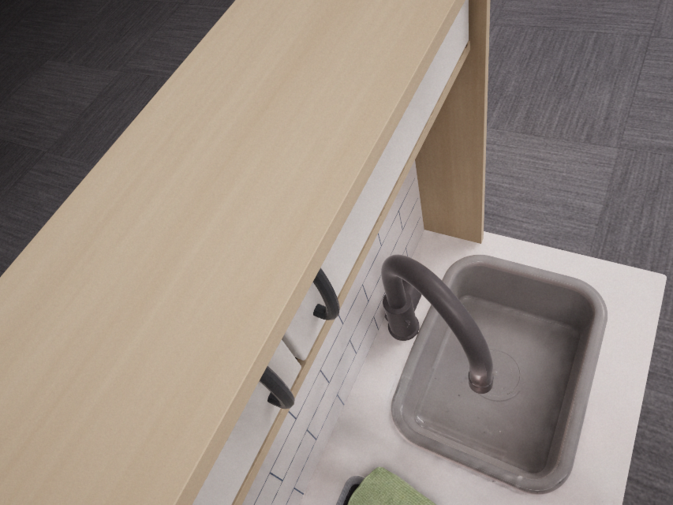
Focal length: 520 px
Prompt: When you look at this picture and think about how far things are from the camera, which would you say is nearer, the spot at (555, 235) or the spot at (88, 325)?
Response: spot at (88, 325)

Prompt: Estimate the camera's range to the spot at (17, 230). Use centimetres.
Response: 184.1

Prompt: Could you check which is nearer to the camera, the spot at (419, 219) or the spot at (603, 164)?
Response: spot at (419, 219)

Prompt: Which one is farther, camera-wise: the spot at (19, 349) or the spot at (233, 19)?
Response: spot at (233, 19)

